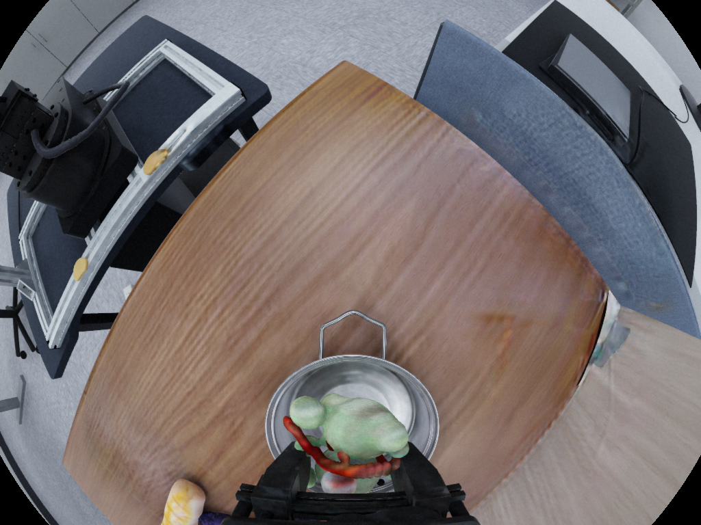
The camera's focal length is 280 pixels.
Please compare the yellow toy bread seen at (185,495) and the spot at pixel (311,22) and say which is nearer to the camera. The yellow toy bread seen at (185,495) is closest.
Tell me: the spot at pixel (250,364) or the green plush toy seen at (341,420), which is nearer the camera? The green plush toy seen at (341,420) is the nearer one.
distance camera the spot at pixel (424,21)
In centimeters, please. 104.5 centimeters from the camera.
